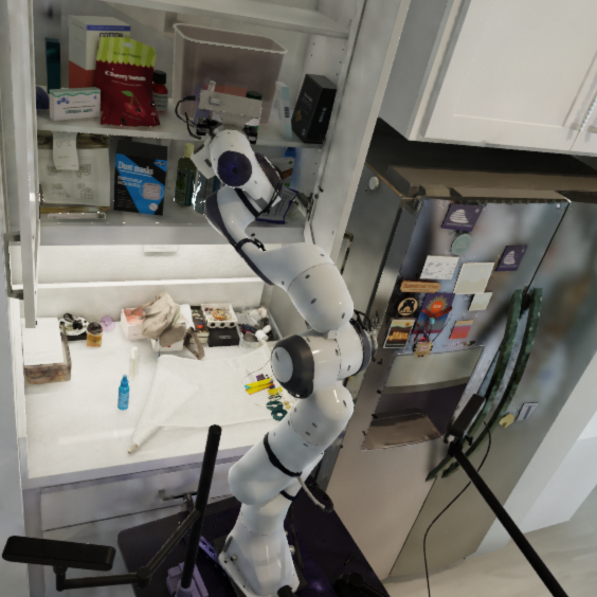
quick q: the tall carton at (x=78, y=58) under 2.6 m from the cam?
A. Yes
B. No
A
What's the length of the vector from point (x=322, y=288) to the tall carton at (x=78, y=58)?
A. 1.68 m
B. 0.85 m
B
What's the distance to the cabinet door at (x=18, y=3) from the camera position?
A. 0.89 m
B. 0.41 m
A
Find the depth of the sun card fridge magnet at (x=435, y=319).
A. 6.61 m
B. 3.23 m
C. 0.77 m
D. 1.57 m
D
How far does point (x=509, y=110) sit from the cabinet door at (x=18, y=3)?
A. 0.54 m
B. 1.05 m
B
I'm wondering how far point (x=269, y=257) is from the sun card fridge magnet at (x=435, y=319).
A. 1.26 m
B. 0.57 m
B
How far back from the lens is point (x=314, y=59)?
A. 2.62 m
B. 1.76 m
B
